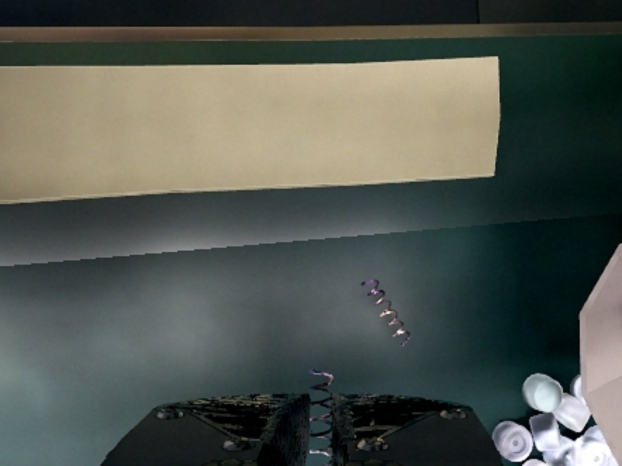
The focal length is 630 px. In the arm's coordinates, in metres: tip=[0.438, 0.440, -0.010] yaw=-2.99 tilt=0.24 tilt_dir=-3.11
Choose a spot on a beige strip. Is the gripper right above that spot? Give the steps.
Beige strip: at (438, 126)
Where the gripper would land: (297, 380)
Error right in the image ≈ 0.048 m
Error up in the image ≈ 0.086 m
Image right, in the arm's axes = (cos(yaw), sin(yaw)) = (cos(-2.99), sin(-2.99)) = (-0.989, -0.151)
Image up, in the arm's axes = (-sin(yaw), cos(yaw)) = (0.151, -0.989)
Move = error right × image right + error up × image up = 0.048 × (-0.989, -0.151) + 0.086 × (0.151, -0.989) = (-0.034, -0.092) m
Target = tip + move = (0.438, 0.440) + (-0.034, -0.092) = (0.404, 0.348) m
Length of the move = √((-0.034)² + (-0.092)²) = 0.098 m
Lined up (within 0.02 m)? 0.098 ≥ 0.02, so no
